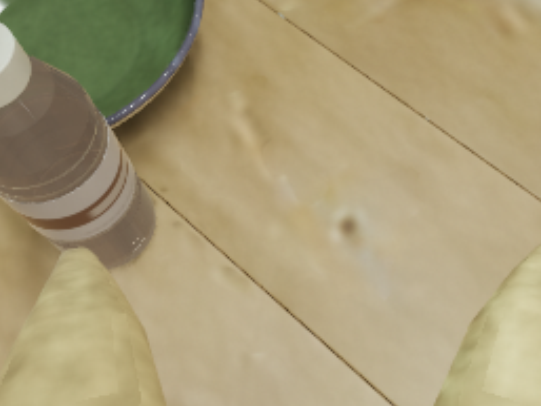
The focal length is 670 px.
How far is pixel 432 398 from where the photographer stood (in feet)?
1.167

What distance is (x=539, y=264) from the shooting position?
13.8 centimetres

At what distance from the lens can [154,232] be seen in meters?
0.411

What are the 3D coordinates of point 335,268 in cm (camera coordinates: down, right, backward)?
(3.7, 3.9, -39.0)

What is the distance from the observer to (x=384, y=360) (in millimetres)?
366

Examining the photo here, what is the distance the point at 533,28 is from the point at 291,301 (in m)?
0.254

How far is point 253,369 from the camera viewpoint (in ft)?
1.221

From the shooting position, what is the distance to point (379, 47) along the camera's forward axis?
45.1cm

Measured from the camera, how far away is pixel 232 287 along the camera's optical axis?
0.392 metres

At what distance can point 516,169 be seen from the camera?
1.326 feet

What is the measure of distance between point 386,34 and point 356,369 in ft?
0.746

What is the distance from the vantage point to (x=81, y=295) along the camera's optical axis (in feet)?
0.438

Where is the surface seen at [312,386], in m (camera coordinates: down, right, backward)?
(0.097, 0.024, -0.365)

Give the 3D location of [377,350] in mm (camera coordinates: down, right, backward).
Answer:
(80, 60, -369)
